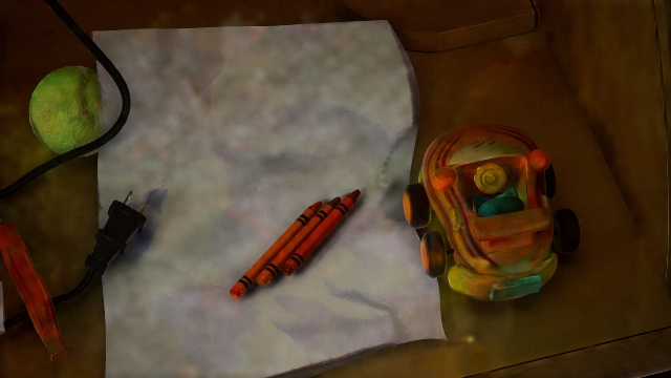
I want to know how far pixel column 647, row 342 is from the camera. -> The scene depth at pixel column 647, row 342 is 41.8 inches.
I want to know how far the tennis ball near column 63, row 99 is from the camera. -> The scene depth at the tennis ball near column 63, row 99 is 45.5 inches.
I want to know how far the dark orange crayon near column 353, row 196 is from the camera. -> The scene depth at the dark orange crayon near column 353, row 196 is 45.0 inches.
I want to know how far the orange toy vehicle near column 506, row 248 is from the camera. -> The scene depth at the orange toy vehicle near column 506, row 248 is 41.4 inches.
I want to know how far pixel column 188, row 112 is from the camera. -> The scene depth at pixel column 188, row 112 is 46.7 inches.
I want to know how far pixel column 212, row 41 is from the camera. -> The scene depth at pixel column 212, row 41 is 46.8 inches.
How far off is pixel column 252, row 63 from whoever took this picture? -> From the viewpoint of this photo, pixel column 252, row 63 is 47.2 inches away.
